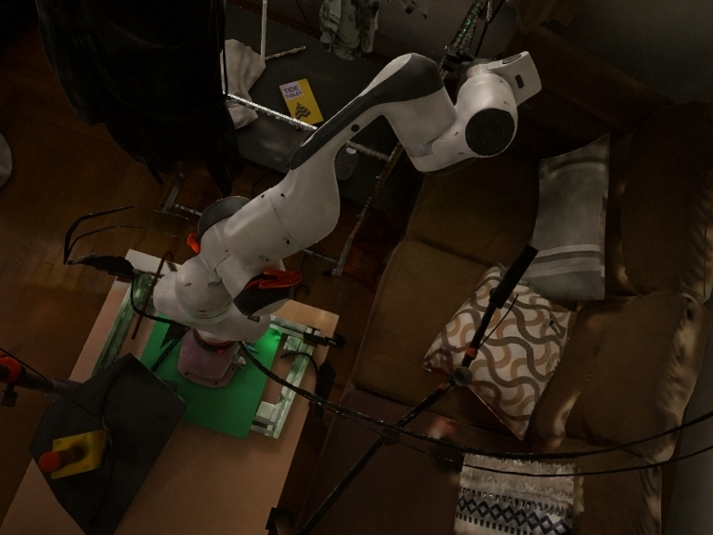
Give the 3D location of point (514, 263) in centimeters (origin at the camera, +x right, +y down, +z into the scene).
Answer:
(33.9, -0.9, 129.5)

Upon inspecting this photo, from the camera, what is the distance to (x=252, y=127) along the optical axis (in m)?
2.198

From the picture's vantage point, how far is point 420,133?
885 mm

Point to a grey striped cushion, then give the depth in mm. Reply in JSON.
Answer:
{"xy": [575, 200], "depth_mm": 2149}

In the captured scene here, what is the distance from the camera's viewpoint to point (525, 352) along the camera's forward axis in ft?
6.280

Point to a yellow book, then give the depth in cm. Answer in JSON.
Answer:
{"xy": [306, 112], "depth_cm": 222.4}

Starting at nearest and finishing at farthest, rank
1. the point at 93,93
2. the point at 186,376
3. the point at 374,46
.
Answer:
1. the point at 93,93
2. the point at 186,376
3. the point at 374,46

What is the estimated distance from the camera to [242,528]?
1.622 m

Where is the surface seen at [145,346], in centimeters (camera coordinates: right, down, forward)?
(-55.3, 20.9, 165.7)

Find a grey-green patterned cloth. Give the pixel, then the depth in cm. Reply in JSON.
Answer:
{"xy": [345, 43], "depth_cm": 127.9}

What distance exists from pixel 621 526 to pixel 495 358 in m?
0.585

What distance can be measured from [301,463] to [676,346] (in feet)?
4.635

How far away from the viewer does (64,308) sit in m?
2.385

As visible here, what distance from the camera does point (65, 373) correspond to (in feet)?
7.647

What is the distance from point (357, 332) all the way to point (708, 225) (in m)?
1.359

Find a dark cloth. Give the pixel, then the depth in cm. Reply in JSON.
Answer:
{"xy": [169, 98], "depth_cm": 161.8}

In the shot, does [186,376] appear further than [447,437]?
No

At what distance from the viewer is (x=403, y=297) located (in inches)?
84.41

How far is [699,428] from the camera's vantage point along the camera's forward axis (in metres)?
1.990

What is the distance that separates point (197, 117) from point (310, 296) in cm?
100.3

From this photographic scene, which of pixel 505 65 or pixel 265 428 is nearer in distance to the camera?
pixel 505 65

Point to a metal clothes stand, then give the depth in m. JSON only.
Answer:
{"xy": [369, 151], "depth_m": 1.793}
